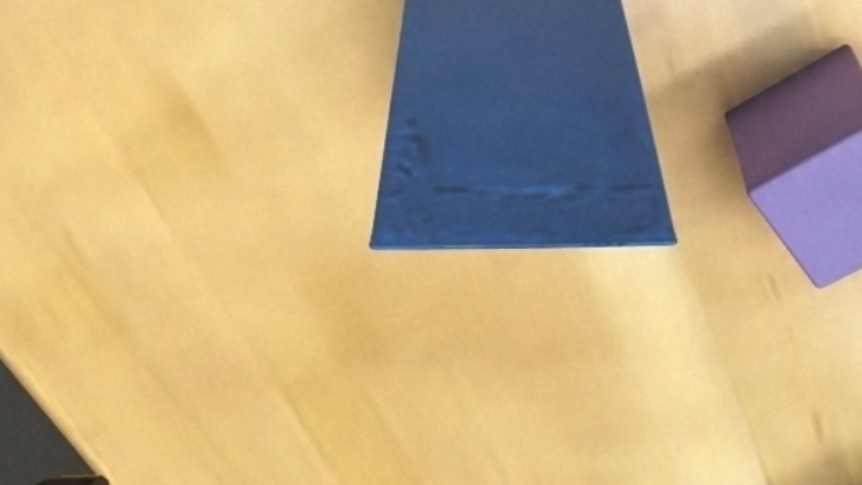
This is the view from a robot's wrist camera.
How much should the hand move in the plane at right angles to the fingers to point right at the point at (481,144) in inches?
0.3 inches to the left, 0.7 inches up.
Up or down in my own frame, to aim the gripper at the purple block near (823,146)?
Down.
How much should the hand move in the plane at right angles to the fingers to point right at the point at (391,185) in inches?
0.7 inches to the left, 0.7 inches up.
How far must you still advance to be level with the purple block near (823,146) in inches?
Roughly 5.1 inches.
